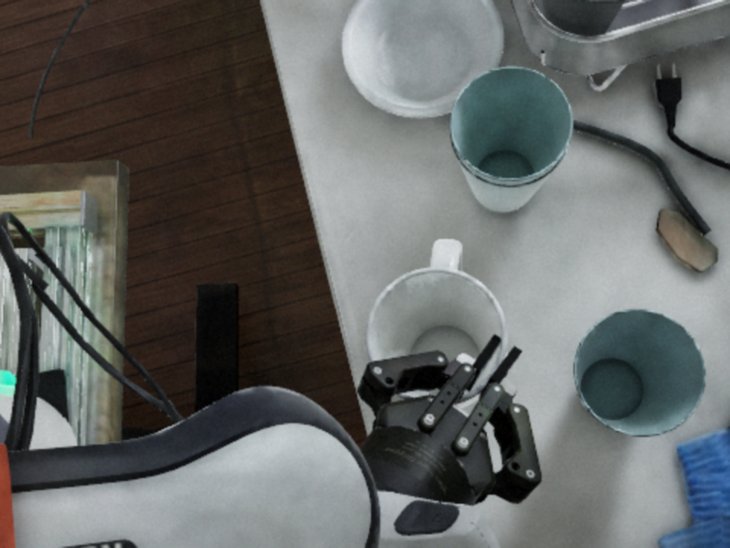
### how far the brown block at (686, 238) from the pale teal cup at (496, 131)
Approx. 7.1 inches

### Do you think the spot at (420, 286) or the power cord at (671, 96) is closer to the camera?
The spot at (420, 286)

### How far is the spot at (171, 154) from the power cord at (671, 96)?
Approx. 48.0 inches

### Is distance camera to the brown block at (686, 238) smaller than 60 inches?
Yep

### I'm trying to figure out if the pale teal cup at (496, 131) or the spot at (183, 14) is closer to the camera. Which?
The pale teal cup at (496, 131)

